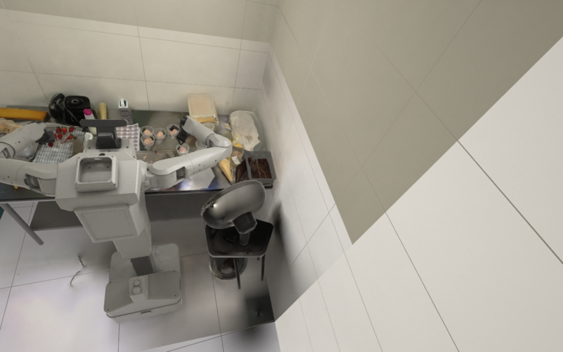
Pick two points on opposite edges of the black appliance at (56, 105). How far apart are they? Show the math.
Physical span ~ 20.4 cm
Endpoints: (55, 120), (57, 93)
Apparent span = sqrt((57 - 55)**2 + (120 - 93)**2) = 27 px
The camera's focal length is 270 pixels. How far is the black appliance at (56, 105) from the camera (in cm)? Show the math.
Depth = focal length * physical span / apparent span = 270 * 20.4 / 27 = 204.0 cm
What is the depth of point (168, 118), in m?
2.403
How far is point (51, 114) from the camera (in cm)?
203.8
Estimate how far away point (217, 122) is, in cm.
236.4
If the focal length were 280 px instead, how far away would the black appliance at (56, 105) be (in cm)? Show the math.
Depth = focal length * physical span / apparent span = 280 * 20.4 / 27 = 211.6 cm
